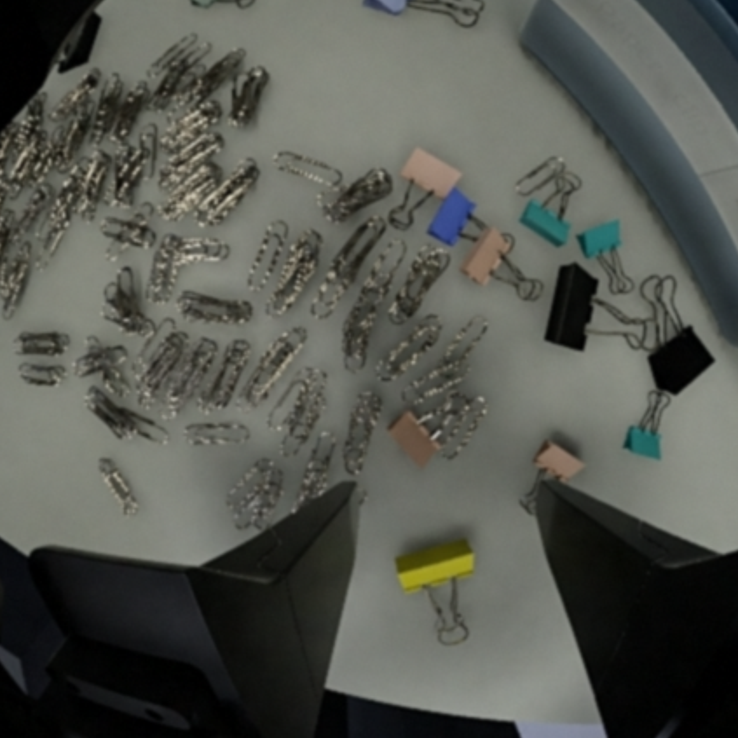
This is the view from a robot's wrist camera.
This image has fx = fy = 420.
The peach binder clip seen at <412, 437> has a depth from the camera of 16.0 centimeters.
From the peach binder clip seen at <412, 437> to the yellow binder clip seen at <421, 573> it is 6.0 centimeters.
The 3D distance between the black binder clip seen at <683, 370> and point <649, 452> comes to 4.3 centimeters.
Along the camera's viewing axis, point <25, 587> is 23.8 centimeters out.
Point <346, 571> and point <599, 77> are 19.7 centimeters apart.
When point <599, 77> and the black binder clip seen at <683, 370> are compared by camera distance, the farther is the black binder clip seen at <683, 370>.
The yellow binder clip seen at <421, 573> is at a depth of 16.0 centimeters.
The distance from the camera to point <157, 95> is 14.4 centimeters.
